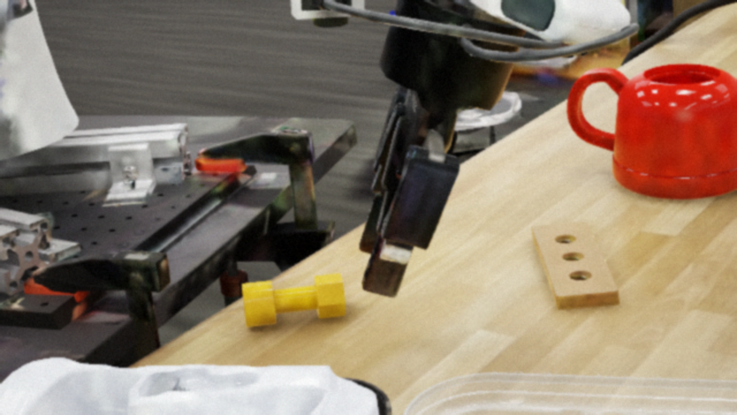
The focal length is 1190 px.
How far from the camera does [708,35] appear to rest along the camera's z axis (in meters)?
1.378

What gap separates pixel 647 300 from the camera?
77.2 centimetres

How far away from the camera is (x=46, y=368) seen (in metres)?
0.639

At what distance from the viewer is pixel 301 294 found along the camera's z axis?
0.786 metres

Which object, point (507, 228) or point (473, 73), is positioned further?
point (507, 228)

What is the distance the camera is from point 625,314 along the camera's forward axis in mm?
757

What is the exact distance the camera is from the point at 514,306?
30.83 inches

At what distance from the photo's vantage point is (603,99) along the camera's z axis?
118.5 cm

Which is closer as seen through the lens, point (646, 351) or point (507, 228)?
point (646, 351)

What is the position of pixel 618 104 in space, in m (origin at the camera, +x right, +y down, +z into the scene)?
(0.199, -0.082, 0.948)

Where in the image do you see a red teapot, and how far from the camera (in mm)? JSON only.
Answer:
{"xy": [678, 130], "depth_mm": 905}

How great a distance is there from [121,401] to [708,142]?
0.495m

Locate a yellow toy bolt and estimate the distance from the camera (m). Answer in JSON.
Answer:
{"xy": [316, 295], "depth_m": 0.786}

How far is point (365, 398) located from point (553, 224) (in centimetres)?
32.5

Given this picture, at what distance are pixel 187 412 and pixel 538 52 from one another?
24.9 centimetres

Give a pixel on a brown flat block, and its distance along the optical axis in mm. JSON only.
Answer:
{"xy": [563, 259], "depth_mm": 817}

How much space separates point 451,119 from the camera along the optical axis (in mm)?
658

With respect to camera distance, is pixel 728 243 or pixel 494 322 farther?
pixel 728 243

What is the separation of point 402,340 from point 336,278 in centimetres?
6.7

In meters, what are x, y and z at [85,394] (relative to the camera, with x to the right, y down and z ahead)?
(-0.153, 0.101, 0.645)
